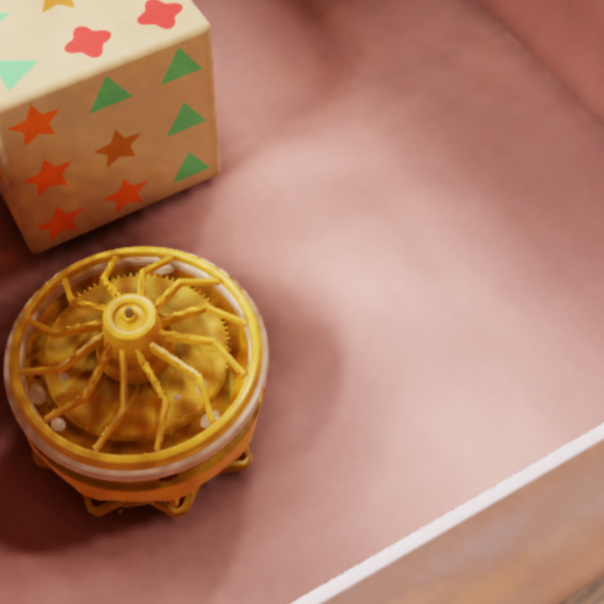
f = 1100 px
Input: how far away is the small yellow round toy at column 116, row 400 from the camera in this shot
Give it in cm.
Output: 20.4
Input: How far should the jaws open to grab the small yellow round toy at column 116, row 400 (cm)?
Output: 4.9
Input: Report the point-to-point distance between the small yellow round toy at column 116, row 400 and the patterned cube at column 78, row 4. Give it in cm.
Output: 8.5
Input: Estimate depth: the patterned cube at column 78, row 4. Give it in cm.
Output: 23.3
